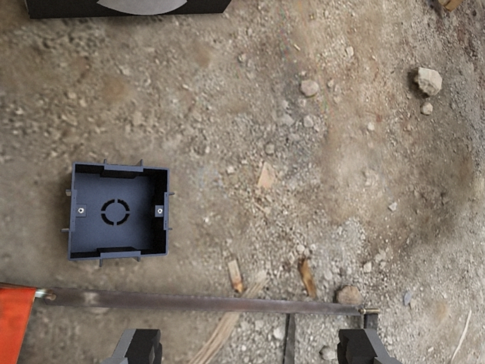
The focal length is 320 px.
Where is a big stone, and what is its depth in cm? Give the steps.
Position in the image: (427, 77)
Endpoints: (411, 83), (441, 83)
Apparent span = 441 − 411 = 30 px
Actual span ≈ 4.0 cm
Distance = focal length × actual span / apparent span = 320 × 4.0 / 30 = 42.7 cm
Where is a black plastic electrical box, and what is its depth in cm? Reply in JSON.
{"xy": [93, 243], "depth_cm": 25.1}
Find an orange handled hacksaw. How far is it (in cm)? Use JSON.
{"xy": [11, 308], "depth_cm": 21.0}
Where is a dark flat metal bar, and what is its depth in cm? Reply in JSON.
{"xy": [289, 340], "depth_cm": 32.1}
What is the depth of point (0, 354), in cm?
20.5
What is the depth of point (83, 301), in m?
0.23
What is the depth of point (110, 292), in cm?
24.4
